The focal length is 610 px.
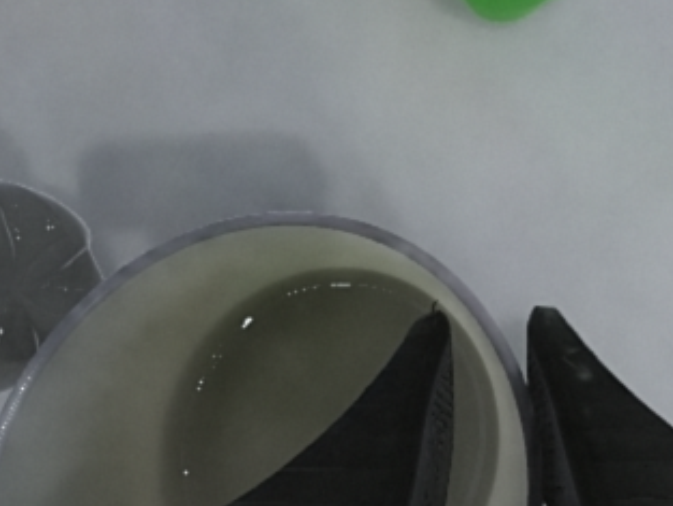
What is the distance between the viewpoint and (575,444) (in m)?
0.072

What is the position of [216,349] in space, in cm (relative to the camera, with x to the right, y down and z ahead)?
(-3.0, 2.5, 18.5)

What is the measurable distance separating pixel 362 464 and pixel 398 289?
0.349 ft

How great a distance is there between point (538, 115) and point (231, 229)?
15.3 centimetres

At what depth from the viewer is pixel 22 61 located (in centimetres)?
24.8

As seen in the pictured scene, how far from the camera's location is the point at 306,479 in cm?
7.4

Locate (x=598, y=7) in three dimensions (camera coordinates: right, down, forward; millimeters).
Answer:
(105, -99, 220)

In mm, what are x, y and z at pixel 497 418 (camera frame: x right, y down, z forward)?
(44, 43, 164)

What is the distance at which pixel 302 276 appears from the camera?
7.11 inches

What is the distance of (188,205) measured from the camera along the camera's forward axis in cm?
23.1

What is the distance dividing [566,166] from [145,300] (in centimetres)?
15.4

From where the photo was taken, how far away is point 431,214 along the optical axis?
0.218m

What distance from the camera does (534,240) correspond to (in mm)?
212

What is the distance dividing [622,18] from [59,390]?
22.0cm

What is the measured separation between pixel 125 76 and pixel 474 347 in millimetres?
164

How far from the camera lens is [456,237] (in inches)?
8.50

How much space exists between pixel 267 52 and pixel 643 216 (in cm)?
15.5

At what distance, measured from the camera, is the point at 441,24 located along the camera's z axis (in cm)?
22.8
